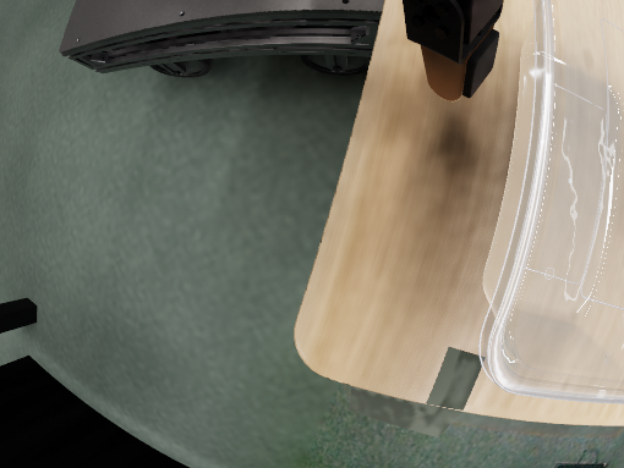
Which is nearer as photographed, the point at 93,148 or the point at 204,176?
the point at 204,176

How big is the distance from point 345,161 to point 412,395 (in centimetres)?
12.2

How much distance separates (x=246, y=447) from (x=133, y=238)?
0.723m

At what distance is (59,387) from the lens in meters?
0.866

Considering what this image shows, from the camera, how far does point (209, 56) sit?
0.498 meters

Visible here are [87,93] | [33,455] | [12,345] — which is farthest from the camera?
[12,345]

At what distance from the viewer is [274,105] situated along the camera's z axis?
76.2 centimetres

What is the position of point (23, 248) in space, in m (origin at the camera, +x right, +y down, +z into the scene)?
(-1.158, 0.081, 0.943)

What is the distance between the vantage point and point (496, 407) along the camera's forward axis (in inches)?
5.58

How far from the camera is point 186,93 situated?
2.610 ft

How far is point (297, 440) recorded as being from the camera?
808 millimetres

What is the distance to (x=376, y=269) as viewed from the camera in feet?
0.484

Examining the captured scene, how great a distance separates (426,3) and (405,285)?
11.6 cm

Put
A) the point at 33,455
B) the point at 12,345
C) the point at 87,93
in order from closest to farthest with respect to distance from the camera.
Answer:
1. the point at 33,455
2. the point at 87,93
3. the point at 12,345

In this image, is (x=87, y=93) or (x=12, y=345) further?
(x=12, y=345)

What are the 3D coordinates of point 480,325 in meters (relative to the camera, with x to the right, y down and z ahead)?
(0.083, 0.046, 0.141)

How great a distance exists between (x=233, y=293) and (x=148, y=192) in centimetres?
37.5

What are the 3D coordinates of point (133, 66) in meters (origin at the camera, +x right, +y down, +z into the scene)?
(-0.356, -0.338, 0.523)

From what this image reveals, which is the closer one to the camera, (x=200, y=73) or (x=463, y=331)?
(x=463, y=331)

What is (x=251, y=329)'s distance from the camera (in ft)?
2.643

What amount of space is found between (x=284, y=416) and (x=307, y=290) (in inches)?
32.22

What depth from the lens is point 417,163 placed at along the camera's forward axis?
0.465ft

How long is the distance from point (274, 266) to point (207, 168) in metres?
0.310
